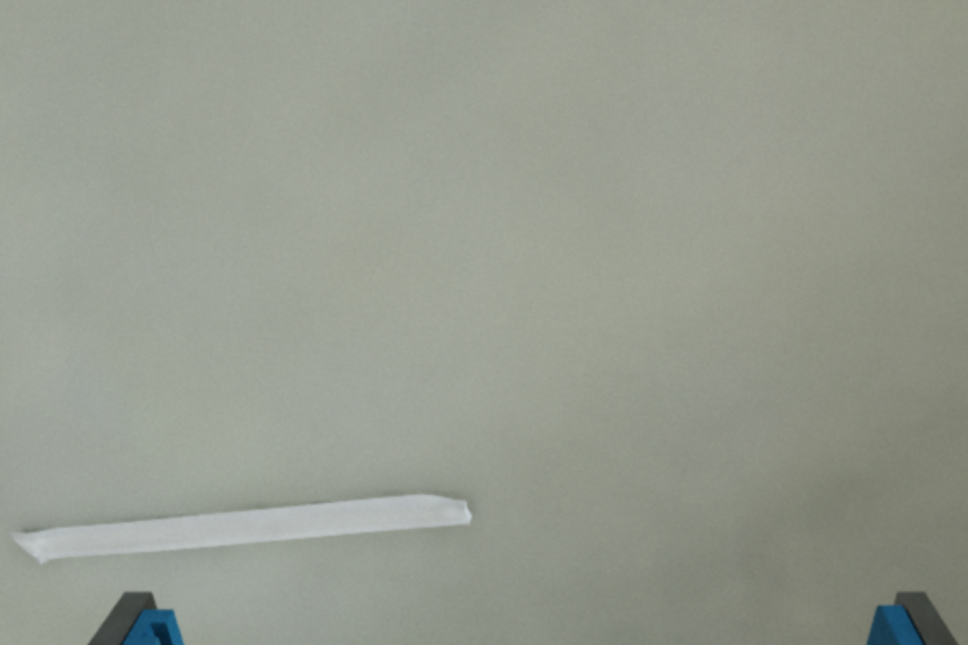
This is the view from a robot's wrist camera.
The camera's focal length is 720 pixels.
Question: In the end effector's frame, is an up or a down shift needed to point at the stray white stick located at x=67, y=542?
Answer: Down.

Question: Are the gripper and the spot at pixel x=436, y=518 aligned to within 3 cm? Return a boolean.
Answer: False

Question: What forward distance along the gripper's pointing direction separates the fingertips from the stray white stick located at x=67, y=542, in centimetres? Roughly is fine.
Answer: Around 10 cm.

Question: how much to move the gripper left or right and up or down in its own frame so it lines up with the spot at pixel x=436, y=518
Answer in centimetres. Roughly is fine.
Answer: 3 cm to the left / 6 cm down.

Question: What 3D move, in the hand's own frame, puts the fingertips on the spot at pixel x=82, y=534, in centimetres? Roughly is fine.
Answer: 14 cm to the left / 8 cm down / 10 cm forward.

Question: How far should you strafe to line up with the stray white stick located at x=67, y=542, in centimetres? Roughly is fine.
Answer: 15 cm to the left.

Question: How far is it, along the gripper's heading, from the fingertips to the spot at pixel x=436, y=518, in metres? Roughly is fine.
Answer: Around 0.09 m.

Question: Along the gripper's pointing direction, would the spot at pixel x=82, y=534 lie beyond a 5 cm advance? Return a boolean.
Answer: True

